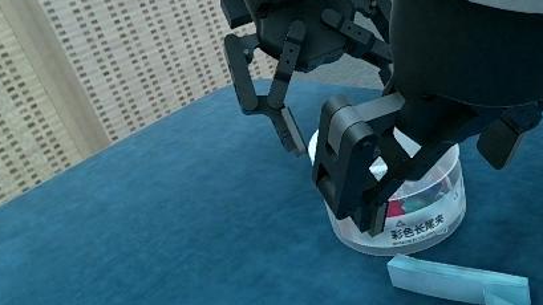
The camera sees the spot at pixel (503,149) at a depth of 26 centimeters.
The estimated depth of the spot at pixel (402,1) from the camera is 16 centimeters.
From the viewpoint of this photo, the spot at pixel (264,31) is 35 centimeters away.
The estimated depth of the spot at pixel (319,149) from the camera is 21 centimeters.
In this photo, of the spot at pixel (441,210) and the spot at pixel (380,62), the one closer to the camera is the spot at pixel (441,210).
